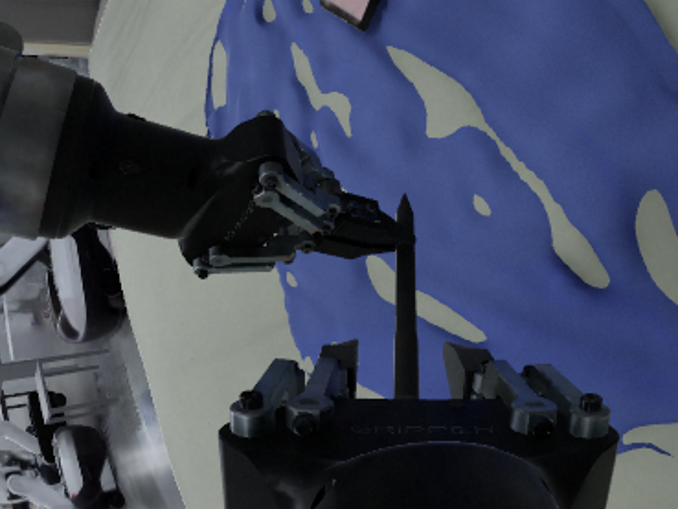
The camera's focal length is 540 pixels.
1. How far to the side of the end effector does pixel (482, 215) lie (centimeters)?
The left/right displacement of pixel (482, 215) relative to the tool tip is 6.6 centimeters right.
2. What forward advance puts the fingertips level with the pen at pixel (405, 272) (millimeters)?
The along-axis distance from the fingertips to the pen at pixel (405, 272) works out to 65 millimeters.
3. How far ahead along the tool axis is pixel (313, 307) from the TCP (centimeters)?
The forward distance from the fingertips along the gripper's pointing direction to pixel (313, 307) is 30.8 centimeters.
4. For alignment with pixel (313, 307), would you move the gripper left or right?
In the photo, pixel (313, 307) is found to the left of the gripper.
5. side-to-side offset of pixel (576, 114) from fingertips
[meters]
The side-to-side move that centers the gripper on pixel (576, 114) is 0.116 meters right.
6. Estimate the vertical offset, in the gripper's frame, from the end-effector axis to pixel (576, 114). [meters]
The up/down offset of pixel (576, 114) from the tool axis, in the gripper frame, is 0.116 meters up.
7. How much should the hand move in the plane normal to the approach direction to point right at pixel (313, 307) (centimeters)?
The in-plane displacement from the gripper axis to pixel (313, 307) amounts to 7.5 centimeters left and 5.0 centimeters down.
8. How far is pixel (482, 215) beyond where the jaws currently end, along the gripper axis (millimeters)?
Measured along the approach axis, the fingertips are short of pixel (482, 215) by 160 millimeters.
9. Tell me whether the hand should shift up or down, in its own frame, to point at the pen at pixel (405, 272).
For pointing at the pen at pixel (405, 272), the required vertical shift in the gripper's frame is up.
